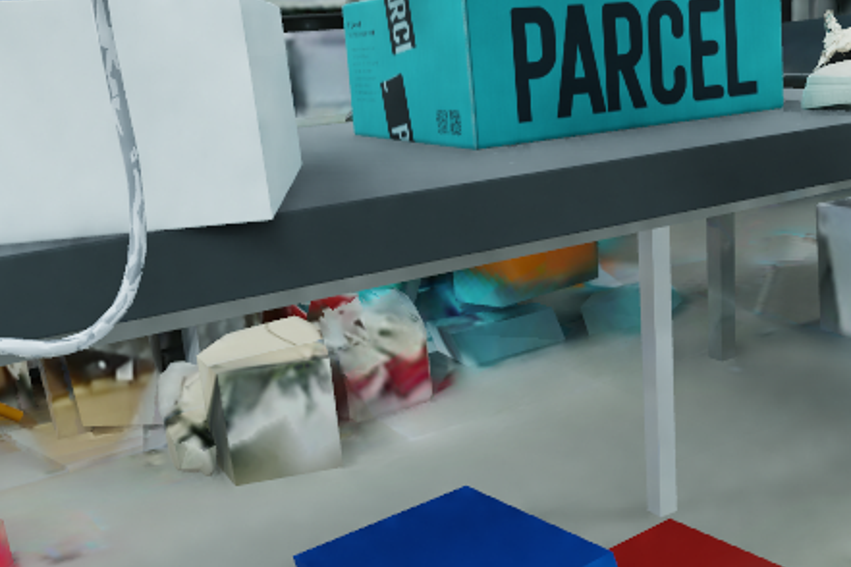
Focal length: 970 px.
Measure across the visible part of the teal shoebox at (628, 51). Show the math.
True size ≈ 48.6 cm
Opposite edges: (349, 75), (781, 39)
Size in the image = √((781 - 349)² + (75 - 39)²) = 433 px
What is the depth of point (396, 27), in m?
1.002
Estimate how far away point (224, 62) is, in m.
0.586
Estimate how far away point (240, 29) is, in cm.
58.2
